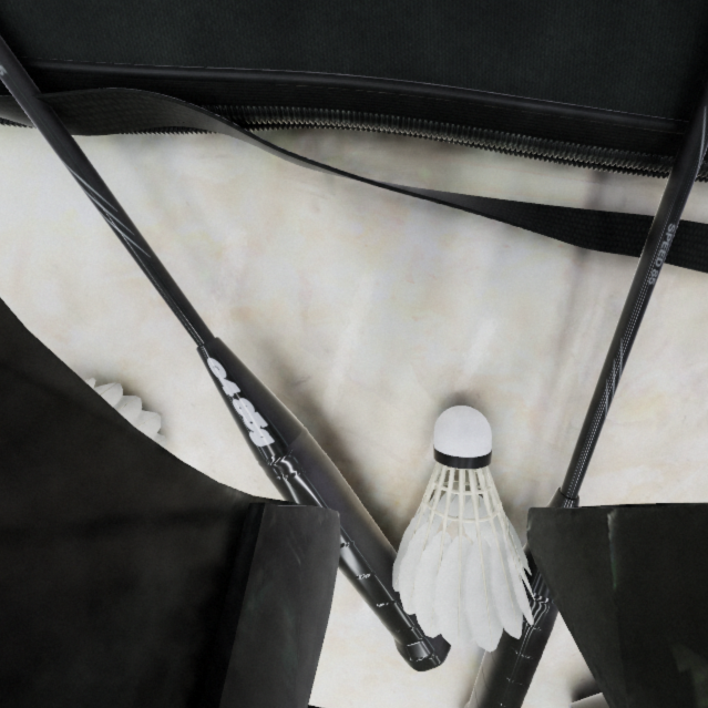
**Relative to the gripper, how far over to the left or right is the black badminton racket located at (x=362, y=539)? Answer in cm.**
2.7 cm to the left.

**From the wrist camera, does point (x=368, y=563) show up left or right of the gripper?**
Left.

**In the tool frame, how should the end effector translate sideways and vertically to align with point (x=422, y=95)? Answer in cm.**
0.3 cm to the left, then 11.9 cm up.

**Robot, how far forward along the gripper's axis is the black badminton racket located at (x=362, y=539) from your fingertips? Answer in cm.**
4.1 cm.

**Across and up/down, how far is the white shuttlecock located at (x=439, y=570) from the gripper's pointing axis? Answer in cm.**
0.6 cm to the right, then 5.3 cm down.

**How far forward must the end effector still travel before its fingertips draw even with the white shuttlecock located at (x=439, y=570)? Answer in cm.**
2.4 cm.

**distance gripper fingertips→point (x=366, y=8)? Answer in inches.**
5.9 in.

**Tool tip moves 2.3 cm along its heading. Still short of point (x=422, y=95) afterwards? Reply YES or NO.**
YES.

